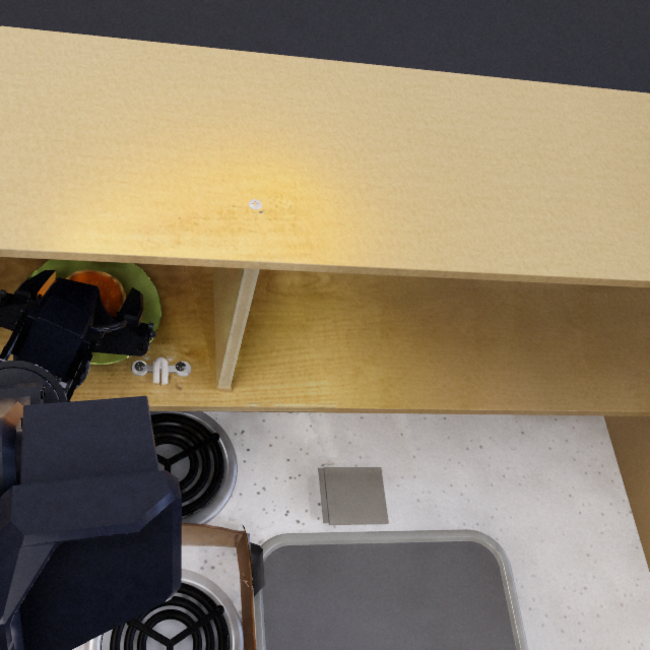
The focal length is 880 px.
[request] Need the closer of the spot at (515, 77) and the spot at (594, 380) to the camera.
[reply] The spot at (594, 380).
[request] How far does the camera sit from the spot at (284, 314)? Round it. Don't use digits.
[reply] Sixty-nine centimetres.
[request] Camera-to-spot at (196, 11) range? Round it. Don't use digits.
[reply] Two hundred eighteen centimetres.
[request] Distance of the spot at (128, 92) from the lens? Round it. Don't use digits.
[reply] Fifty-four centimetres.
